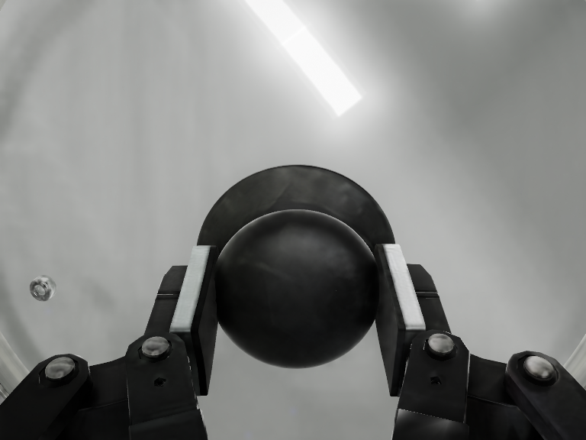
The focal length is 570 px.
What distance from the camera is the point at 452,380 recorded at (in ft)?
0.365

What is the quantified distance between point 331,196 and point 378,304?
0.032 metres

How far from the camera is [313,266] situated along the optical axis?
14.1cm

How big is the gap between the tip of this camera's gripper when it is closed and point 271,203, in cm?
2.0

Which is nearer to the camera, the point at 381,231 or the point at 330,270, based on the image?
the point at 330,270

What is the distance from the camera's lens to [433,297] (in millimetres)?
141

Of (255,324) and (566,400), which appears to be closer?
(566,400)

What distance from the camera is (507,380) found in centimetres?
11.4

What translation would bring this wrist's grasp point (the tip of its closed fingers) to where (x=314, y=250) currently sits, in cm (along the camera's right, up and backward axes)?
(0.4, 0.5, 2.4)

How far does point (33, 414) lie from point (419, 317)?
3.18 inches

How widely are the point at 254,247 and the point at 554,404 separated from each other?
0.074m

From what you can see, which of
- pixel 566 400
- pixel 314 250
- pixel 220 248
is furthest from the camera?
pixel 220 248

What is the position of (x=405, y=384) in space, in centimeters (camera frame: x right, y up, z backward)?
(2.2, -3.2, -11.0)

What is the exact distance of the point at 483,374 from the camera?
119 millimetres

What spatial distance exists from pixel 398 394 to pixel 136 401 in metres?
0.062

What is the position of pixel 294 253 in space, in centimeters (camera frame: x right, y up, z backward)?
(0.0, -0.8, -14.1)

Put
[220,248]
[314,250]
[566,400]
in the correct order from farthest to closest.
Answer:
[220,248], [314,250], [566,400]

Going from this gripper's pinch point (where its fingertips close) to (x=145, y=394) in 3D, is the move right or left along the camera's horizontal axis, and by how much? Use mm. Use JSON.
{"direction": "left", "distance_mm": 29}

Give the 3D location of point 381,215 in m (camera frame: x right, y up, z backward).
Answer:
(0.026, 0.001, -0.165)

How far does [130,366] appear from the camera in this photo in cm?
11.5

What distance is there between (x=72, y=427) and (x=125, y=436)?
1.2 centimetres

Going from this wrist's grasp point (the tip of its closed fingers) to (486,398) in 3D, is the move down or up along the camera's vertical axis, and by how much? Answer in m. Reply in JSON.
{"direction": "down", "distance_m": 0.022}

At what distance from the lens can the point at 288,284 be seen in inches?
5.60

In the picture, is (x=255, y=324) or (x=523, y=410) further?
(x=255, y=324)

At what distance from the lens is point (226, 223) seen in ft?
0.532

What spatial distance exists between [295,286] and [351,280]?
1.4cm

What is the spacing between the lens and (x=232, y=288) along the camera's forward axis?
14.5 cm
